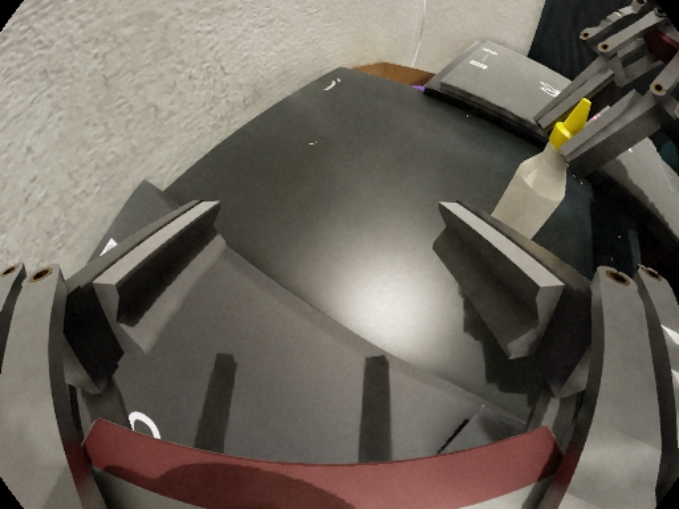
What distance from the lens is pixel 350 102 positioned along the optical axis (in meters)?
0.35

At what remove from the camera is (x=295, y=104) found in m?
0.35

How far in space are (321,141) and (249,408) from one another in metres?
0.27

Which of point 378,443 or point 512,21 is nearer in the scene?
point 378,443

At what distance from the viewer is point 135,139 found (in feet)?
0.76

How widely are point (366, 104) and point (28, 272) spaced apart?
1.549 ft

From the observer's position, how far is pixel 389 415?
14.8 centimetres

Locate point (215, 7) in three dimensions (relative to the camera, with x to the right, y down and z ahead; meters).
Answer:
(-0.142, -0.282, 0.208)

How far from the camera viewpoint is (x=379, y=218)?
0.24 meters

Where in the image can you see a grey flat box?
[515,77]

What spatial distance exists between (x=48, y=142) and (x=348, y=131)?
32.9 cm

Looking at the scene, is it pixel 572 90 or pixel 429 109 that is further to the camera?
pixel 429 109

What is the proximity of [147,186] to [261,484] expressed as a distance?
11.74 inches

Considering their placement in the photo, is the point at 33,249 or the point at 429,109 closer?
the point at 33,249

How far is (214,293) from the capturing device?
0.622 ft

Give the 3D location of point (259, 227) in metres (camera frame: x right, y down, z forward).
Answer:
(-0.070, -0.024, 0.238)

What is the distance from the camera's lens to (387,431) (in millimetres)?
143

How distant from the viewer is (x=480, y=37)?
588mm
